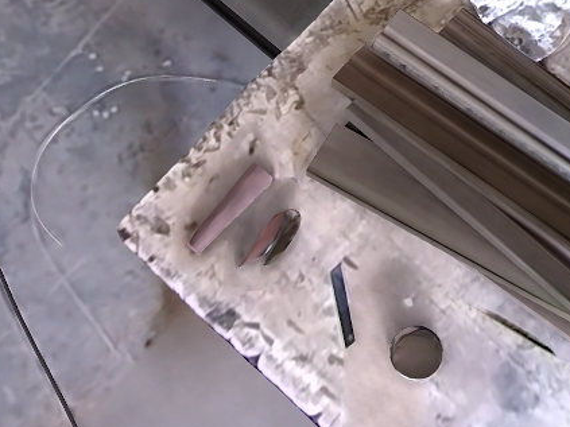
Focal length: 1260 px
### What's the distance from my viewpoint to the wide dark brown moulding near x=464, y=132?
154 centimeters.

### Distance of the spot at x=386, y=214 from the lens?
153 centimeters.

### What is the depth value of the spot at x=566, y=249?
149 centimeters.

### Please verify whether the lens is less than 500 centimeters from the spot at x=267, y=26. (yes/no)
Yes.

